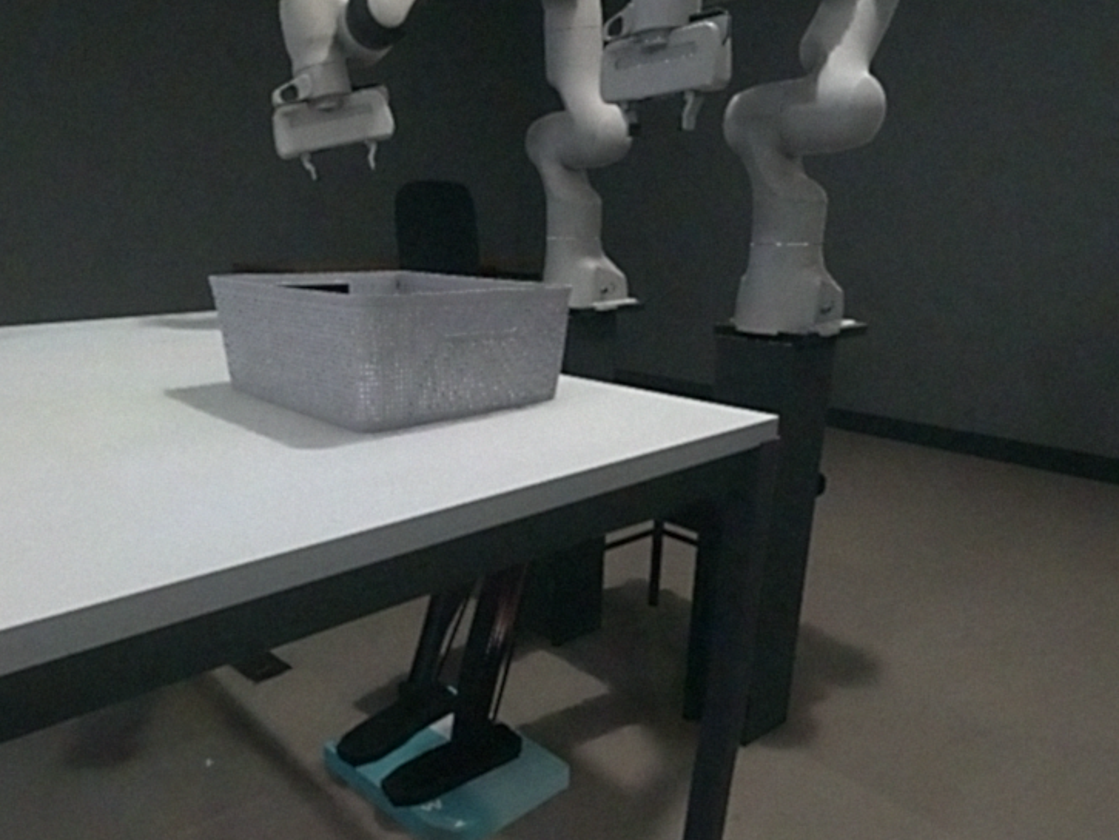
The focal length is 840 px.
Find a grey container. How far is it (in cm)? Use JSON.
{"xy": [436, 352], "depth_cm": 80.4}
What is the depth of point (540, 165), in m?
1.728
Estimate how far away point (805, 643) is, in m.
1.957
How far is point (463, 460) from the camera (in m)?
0.707
